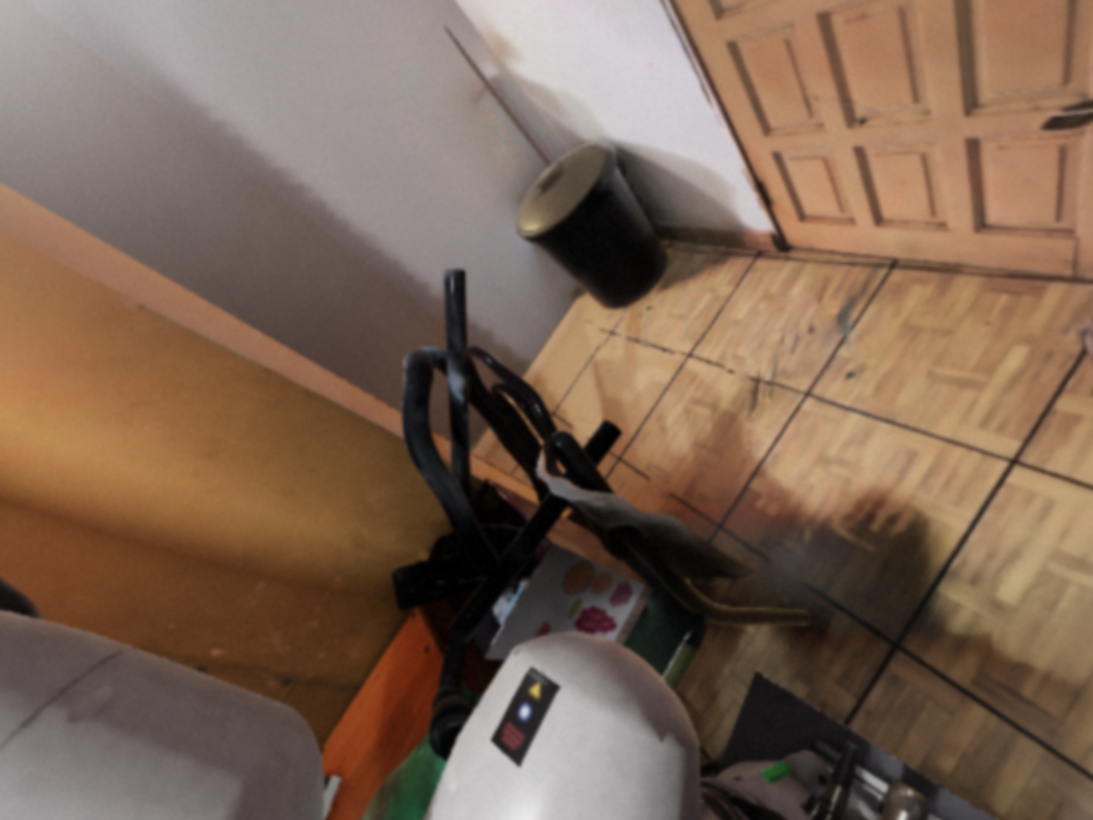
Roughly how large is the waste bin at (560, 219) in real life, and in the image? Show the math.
Real span ≈ 62.6 cm
Edges: (545, 170), (657, 282)
Span in the image = √((657 − 545)² + (282 − 170)²) = 158 px
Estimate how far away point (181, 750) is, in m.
0.158
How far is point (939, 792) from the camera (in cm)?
37.3
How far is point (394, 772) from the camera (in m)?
0.696
